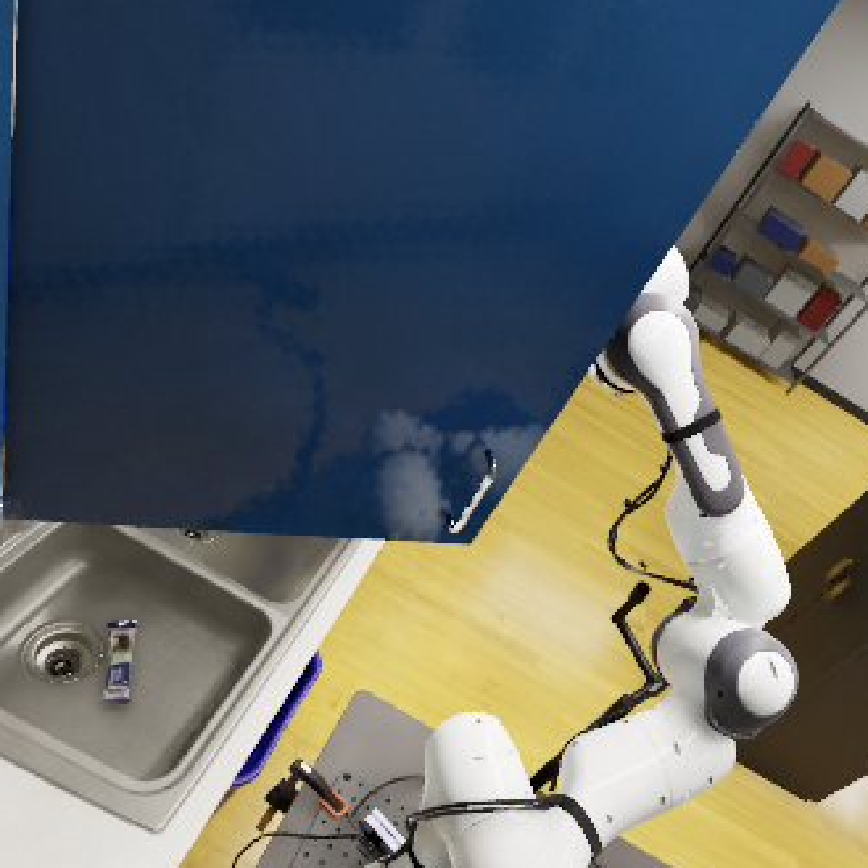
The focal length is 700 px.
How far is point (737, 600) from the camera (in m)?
0.83
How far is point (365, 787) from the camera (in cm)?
112.1
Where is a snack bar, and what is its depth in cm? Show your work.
Position in the image: (122, 650)
Edge pixels: (114, 701), (121, 620)
Apparent size = √((121 - 114)² + (701 - 620)²) = 81 px
True size ≈ 14.9 cm
Distance = focal length × true size / apparent size = 700 × 14.9 / 81 = 128.8 cm
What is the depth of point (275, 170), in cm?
44.7
